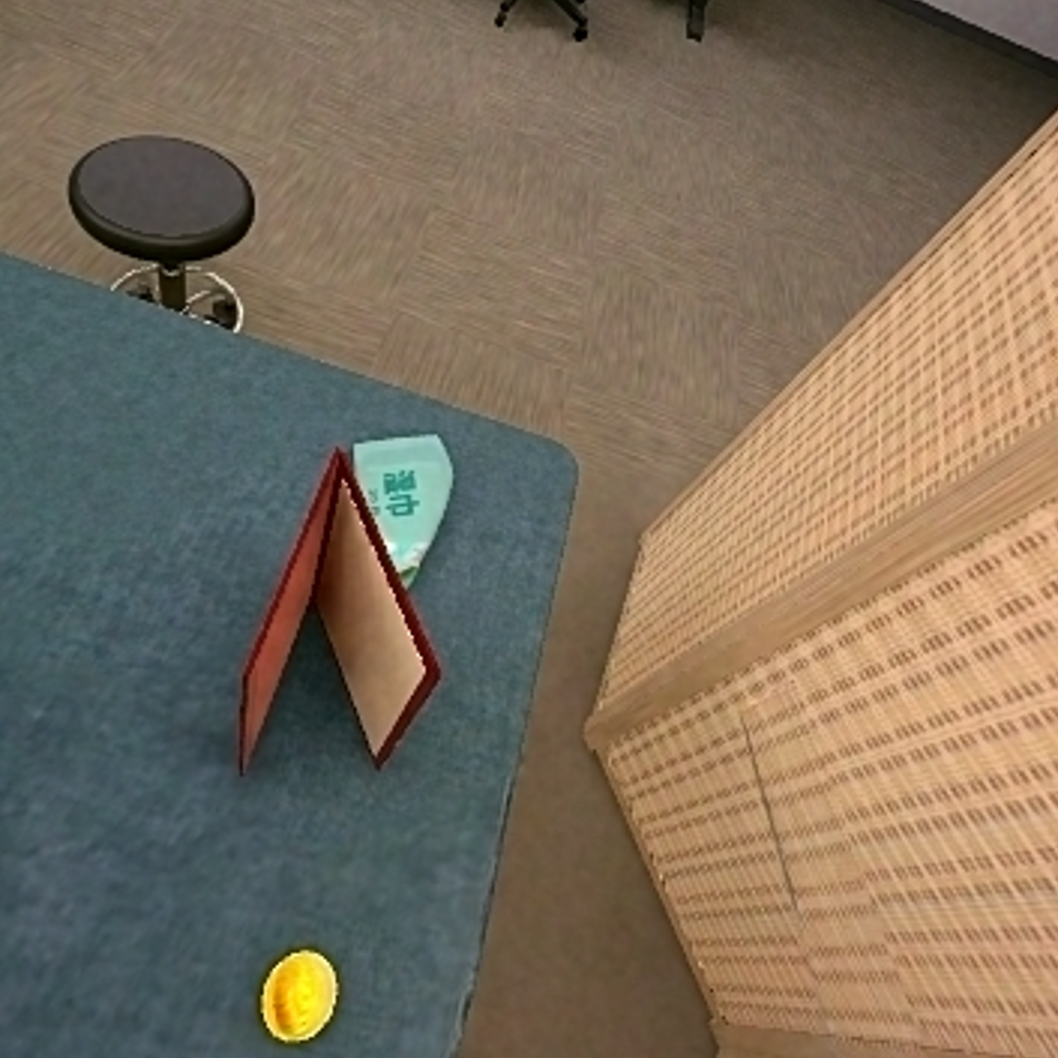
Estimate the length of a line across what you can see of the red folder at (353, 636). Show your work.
Actual span ≈ 10.3 cm
Opposite edges: (273, 604), (440, 672)
Span in the image = √((440 − 273)² + (672 − 604)²) = 180 px
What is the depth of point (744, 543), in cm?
113.0
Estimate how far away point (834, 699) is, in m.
0.86
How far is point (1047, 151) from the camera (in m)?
0.84
